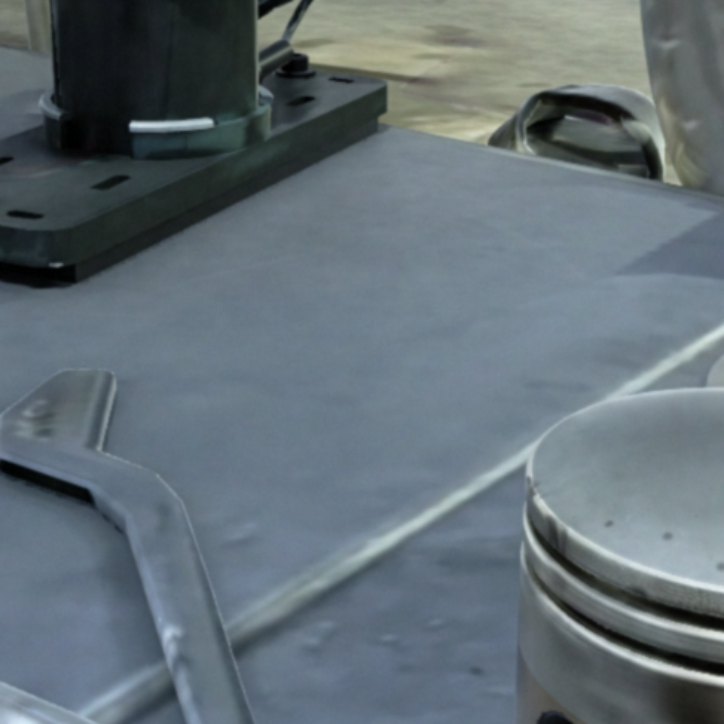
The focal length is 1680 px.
depth to the grey cranked scraper at column 48, row 430 = 14in.
direct distance the grey cranked scraper at column 48, row 430–point column 424, row 479 = 3in.
distance from camera to point column 424, row 479 = 13in.
point column 315, row 699 vs point column 556, row 94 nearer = Point column 315, row 699.
point column 345, row 703 depth estimate = 10in.
point column 695, row 513 distance from point column 315, row 699 = 4in.
